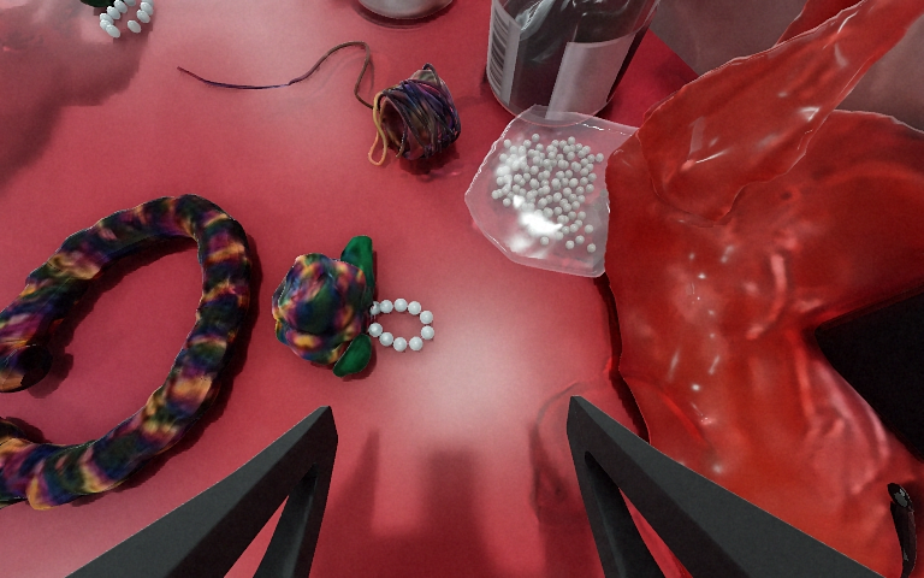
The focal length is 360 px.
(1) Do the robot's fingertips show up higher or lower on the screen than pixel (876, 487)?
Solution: higher
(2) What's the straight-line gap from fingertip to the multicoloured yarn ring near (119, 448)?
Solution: approximately 14.8 centimeters
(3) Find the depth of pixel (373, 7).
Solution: approximately 25.3 centimeters
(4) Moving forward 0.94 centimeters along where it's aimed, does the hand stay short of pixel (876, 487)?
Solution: yes
